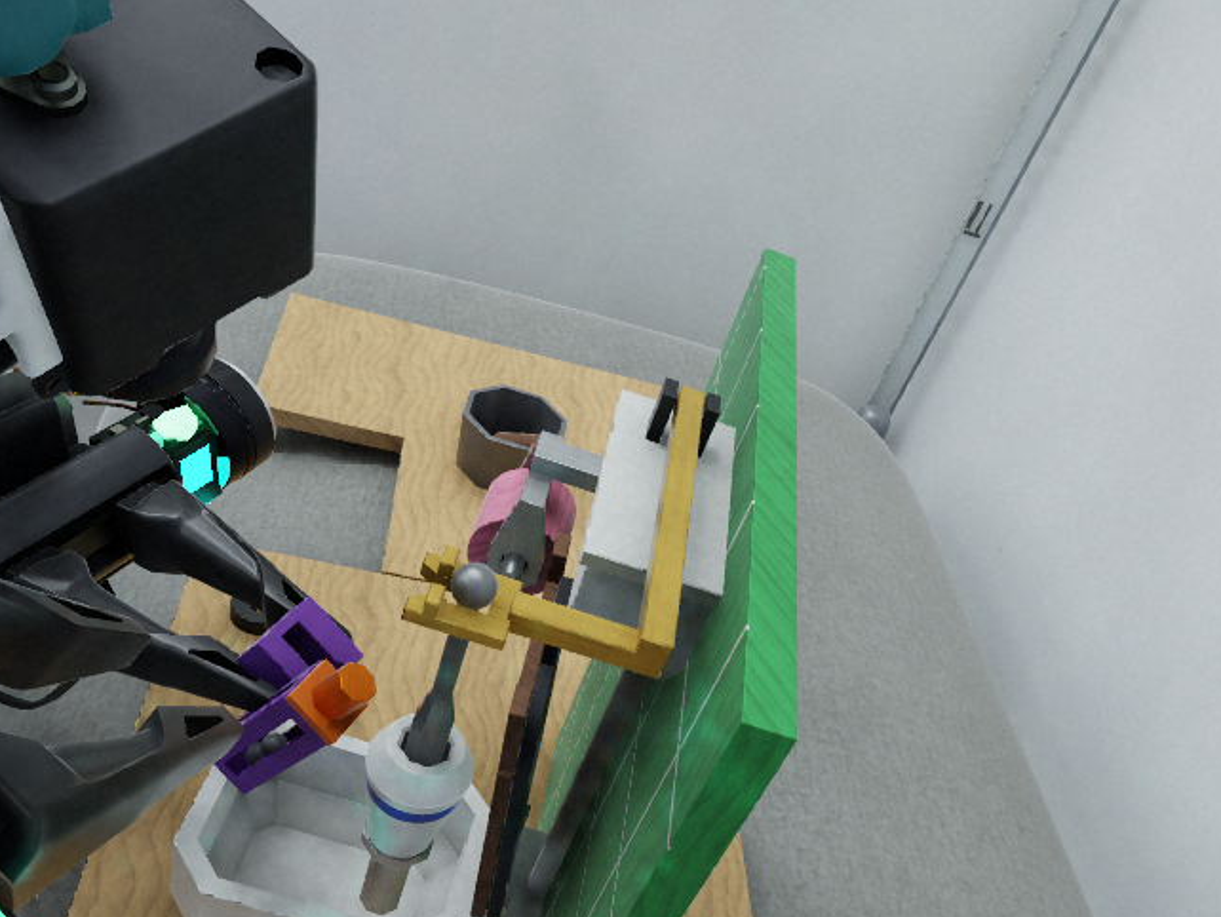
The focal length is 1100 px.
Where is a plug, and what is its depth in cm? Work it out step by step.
Location: (320, 704)
Edge pixels: (307, 722), (364, 665)
Apparent size = √((364 - 307)² + (722 - 665)²) = 81 px
Real size ≈ 1.9 cm
Distance from the camera = focal length · real size / apparent size = 1100 · 1.9 / 81 = 25.8 cm
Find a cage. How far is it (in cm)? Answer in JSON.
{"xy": [293, 659], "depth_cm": 28.8}
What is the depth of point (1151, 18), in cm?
86.8
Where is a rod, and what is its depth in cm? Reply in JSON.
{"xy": [425, 729], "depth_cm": 21.1}
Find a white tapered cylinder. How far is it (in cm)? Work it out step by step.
Location: (392, 805)
Edge pixels: (367, 785), (469, 785)
Apparent size = 469 - 367 = 102 px
Real size ≈ 2.0 cm
Distance from the camera = focal length · real size / apparent size = 1100 · 2.0 / 102 = 21.6 cm
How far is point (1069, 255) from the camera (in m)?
0.91
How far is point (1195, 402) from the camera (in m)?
0.74
